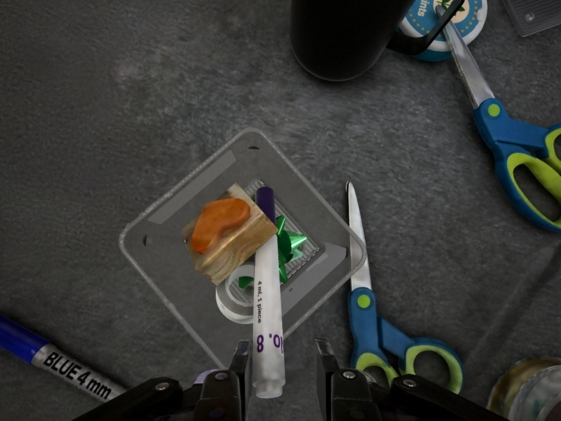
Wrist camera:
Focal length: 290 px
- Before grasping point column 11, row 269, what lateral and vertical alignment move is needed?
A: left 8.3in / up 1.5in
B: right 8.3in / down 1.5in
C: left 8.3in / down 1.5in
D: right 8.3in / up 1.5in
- A: left 8.3in / up 1.5in
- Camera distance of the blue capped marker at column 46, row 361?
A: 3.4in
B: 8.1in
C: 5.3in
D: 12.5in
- B: 8.1in
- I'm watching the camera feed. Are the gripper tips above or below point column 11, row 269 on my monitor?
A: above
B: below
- B: below
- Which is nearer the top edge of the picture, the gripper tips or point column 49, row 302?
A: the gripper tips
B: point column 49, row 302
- B: point column 49, row 302
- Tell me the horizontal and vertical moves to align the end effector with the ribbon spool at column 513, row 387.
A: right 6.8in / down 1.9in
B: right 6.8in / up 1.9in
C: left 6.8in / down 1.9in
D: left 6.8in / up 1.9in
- A: right 6.8in / down 1.9in
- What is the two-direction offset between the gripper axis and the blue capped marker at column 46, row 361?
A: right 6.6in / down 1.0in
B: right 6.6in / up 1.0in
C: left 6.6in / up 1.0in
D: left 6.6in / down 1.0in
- D: left 6.6in / down 1.0in
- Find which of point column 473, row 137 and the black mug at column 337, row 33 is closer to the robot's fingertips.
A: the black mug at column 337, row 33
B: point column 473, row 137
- A: the black mug at column 337, row 33
